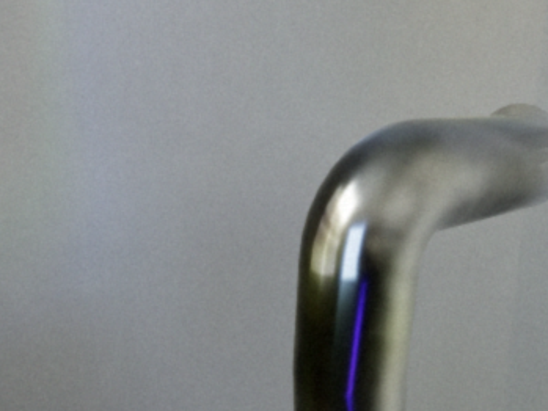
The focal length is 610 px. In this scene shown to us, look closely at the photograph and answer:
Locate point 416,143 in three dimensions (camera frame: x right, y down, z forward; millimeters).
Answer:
(21, -9, 88)

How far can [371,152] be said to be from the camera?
88 millimetres

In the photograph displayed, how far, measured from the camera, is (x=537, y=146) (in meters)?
0.106

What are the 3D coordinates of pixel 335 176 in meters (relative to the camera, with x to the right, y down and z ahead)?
(0.009, -0.004, 0.090)

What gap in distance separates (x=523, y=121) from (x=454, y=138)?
2.6cm

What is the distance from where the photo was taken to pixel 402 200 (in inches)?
3.33

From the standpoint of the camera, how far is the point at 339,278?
0.085 m

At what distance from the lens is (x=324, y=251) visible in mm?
87

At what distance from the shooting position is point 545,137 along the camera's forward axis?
0.357 feet

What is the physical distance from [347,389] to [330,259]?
0.067 ft

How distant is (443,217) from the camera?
0.295 ft

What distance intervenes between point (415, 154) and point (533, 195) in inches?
1.36

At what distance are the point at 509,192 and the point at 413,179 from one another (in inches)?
0.99

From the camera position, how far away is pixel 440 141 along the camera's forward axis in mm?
90

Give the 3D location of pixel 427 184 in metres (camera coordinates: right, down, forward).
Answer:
(0.022, -0.003, 0.086)

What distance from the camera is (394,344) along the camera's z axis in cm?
8.9
